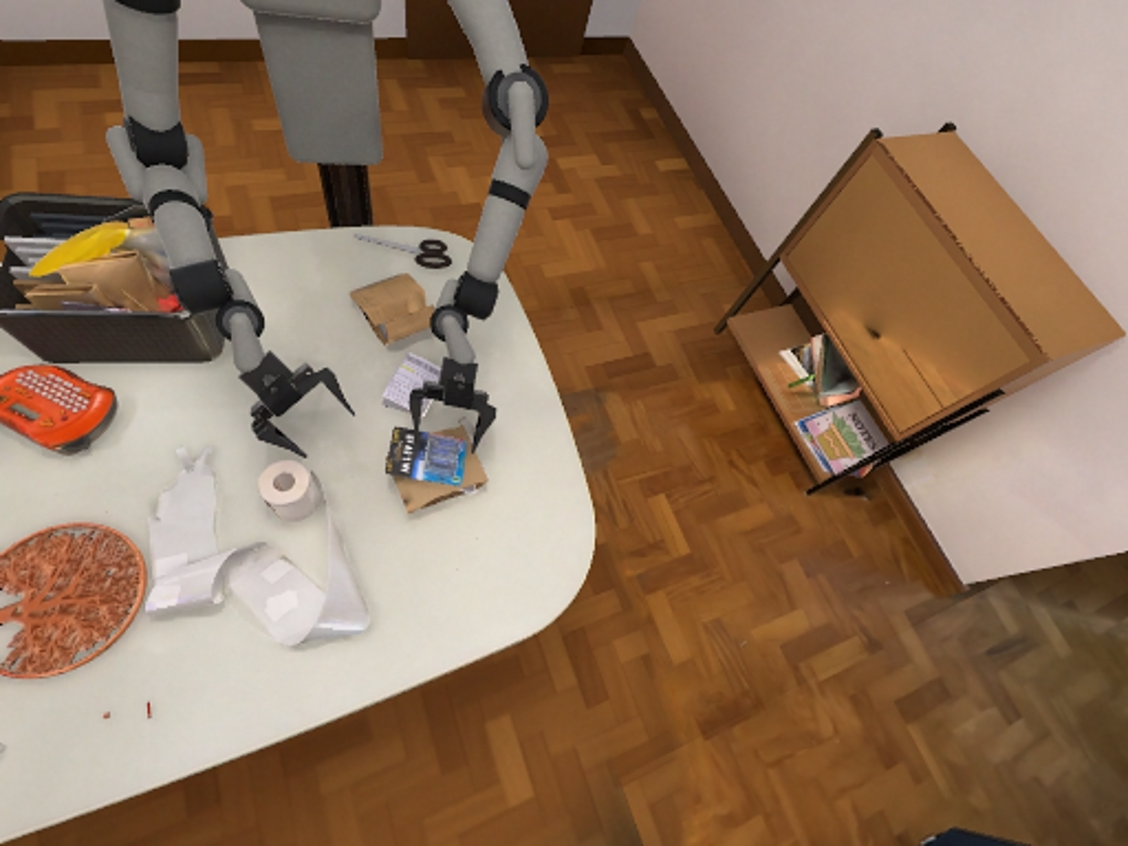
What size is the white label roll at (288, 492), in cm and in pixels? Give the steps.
Real size ≈ 10.4 cm
Edge pixels: (273, 462), (302, 519)
Apparent size = √((302 - 273)² + (519 - 462)²) = 64 px
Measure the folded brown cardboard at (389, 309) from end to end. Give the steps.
Real size ≈ 11.9 cm
Edge pixels: (367, 319), (424, 294)
Apparent size = √((424 - 367)² + (319 - 294)²) = 62 px
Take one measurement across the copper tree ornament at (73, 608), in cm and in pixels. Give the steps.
Real size ≈ 20.7 cm
Edge pixels: (73, 522), (73, 669)
Apparent size = 669 - 522 = 147 px
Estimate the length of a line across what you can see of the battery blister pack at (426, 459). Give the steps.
Real size ≈ 7.5 cm
Edge pixels: (423, 479), (431, 434)
Apparent size = √((431 - 423)² + (479 - 434)²) = 46 px
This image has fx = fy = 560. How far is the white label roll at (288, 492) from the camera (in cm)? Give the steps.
Depth = focal length · real size / apparent size = 560 · 10.4 / 64 = 91.0 cm
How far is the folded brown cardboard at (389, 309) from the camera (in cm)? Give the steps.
Depth = focal length · real size / apparent size = 560 · 11.9 / 62 = 107.5 cm
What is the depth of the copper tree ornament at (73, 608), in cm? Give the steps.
Depth = focal length · real size / apparent size = 560 · 20.7 / 147 = 78.9 cm
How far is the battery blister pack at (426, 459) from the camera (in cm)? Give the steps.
Depth = focal length · real size / apparent size = 560 · 7.5 / 46 = 91.3 cm
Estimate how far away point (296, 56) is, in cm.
88.8
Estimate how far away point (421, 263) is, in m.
1.16
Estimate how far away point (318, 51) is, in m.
0.89
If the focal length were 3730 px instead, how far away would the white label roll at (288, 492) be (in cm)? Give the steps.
Depth = focal length · real size / apparent size = 3730 · 10.4 / 64 = 606.1 cm
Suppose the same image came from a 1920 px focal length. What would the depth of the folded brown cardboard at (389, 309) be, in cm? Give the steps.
Depth = focal length · real size / apparent size = 1920 · 11.9 / 62 = 368.5 cm
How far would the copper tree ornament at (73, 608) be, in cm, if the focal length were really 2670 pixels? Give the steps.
Depth = focal length · real size / apparent size = 2670 · 20.7 / 147 = 376.0 cm
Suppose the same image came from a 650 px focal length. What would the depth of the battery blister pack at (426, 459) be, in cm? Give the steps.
Depth = focal length · real size / apparent size = 650 · 7.5 / 46 = 106.0 cm
